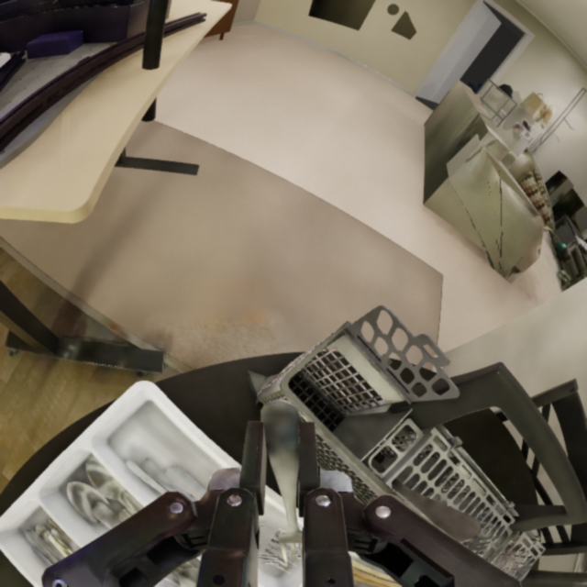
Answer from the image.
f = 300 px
Q: Give the depth of the spot at pixel [105, 309] relative to the camera. Answer in cm.
A: 98.1 cm
Q: What's the distance to the spoon located at [111, 517] from the camera position? Answer in cm.
A: 20.8 cm
Q: what is distance of the metal utensil located at [446, 522] to the camera
Answer in cm.
A: 14.2 cm
Q: The spot at pixel [83, 392] is further than the grey dishwasher cutlery basket located at [390, 416] by how much? Answer in cm.
A: 57.5 cm
Q: Camera-wise, the spot at pixel [186, 261] or the spot at pixel [390, 481], which is closer?
A: The spot at pixel [390, 481]
